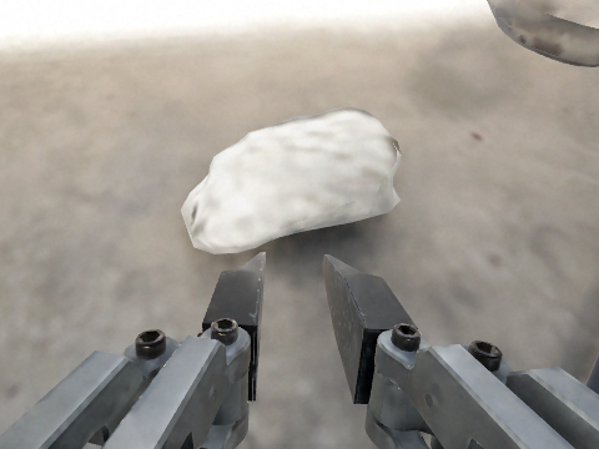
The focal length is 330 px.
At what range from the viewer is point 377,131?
0.791 feet

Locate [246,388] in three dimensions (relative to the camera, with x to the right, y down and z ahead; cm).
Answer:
(-1.1, 3.2, 6.5)

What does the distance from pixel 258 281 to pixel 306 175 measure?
128 millimetres

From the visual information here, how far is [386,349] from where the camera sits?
0.064 metres

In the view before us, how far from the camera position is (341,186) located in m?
0.206

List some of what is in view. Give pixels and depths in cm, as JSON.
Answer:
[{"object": "large off-white chunk", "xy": [355, 178], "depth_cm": 21.0}]

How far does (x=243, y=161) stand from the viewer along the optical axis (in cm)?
22.1

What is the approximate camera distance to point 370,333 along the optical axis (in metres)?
0.073

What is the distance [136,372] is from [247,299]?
34mm

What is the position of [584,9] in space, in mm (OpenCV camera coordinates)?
(114, -87, 142)

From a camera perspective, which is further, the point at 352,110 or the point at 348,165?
the point at 352,110

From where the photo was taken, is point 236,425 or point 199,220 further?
point 199,220

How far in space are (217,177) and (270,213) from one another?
0.052 meters

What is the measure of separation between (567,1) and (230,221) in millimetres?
183

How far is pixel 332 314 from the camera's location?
0.108 metres

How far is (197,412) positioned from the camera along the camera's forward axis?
44mm

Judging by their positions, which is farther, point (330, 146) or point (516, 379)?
point (330, 146)

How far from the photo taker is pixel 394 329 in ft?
0.214
